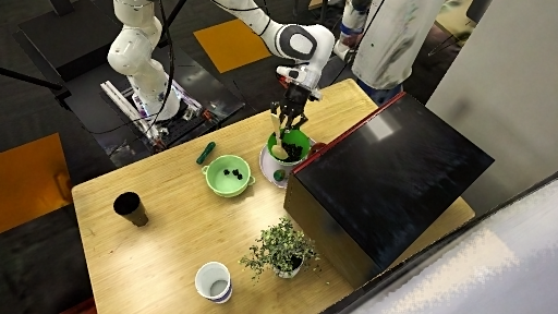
Does the white cup @ (209, 280) lie farther from the camera than the beige spoon @ (276, 148)? (yes/no) No
Measure the straight-line distance from the green plant @ (294, 258) to the white cup @ (209, 280). Looks like 25.6 centimetres.
Need depth of the green pot @ (230, 188) from the camera. 114.2 centimetres, roughly.
